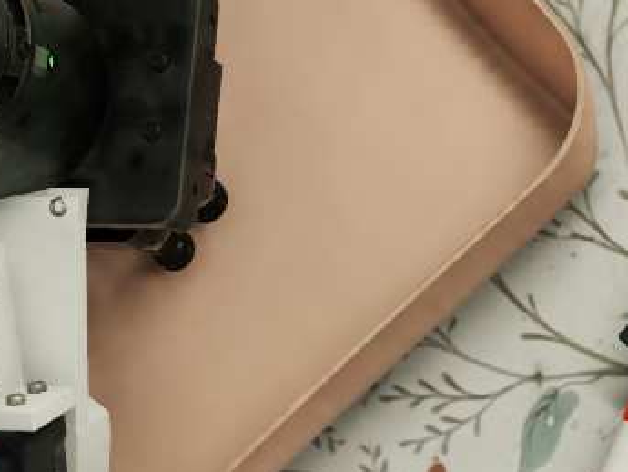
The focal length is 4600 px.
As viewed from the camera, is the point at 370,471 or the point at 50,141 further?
the point at 370,471

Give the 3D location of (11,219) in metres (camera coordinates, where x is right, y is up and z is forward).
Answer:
(-0.077, 0.004, 1.176)

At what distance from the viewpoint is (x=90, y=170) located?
3.860ft

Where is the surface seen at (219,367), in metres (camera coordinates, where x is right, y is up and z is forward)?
(-0.026, -0.037, 1.288)

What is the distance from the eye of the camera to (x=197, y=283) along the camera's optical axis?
1.296 m

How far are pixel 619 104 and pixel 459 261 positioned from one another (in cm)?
7.2

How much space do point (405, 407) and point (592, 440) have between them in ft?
0.185

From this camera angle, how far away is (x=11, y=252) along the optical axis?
117.8 cm

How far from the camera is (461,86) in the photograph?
1277mm

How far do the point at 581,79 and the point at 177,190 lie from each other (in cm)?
12.3

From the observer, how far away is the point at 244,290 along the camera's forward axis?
4.232ft

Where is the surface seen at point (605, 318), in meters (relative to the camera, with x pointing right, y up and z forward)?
(0.079, -0.022, 1.249)

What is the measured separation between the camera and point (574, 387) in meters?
1.248

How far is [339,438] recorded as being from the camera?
4.176ft

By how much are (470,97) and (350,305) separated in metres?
0.067

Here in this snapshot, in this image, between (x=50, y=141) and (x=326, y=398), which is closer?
(x=50, y=141)

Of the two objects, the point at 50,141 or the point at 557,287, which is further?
the point at 557,287

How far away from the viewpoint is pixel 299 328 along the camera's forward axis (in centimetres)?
128.1

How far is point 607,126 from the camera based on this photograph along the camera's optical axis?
1.261 m

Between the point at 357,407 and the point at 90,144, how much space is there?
0.138m

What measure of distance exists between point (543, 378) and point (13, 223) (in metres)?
0.164
